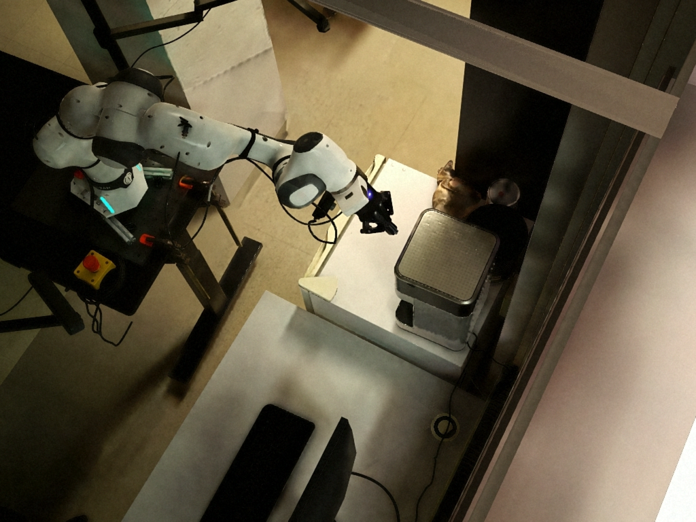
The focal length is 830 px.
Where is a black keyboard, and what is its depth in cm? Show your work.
Location: (238, 502)
Opposite edges: (233, 459), (284, 487)
Apparent size = √((284 - 233)² + (487 - 459)²) = 58 px
Real size ≈ 16.2 cm
Depth = focal length · real size / apparent size = 830 · 16.2 / 58 = 231.8 cm
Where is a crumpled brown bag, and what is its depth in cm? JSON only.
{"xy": [457, 202], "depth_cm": 231.8}
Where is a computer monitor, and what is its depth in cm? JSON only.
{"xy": [310, 506], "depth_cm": 172.6}
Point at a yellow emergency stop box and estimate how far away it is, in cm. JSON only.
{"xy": [94, 269], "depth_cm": 221.9}
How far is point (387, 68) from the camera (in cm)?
360.9
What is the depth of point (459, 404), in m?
2.281
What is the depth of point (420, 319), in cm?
209.9
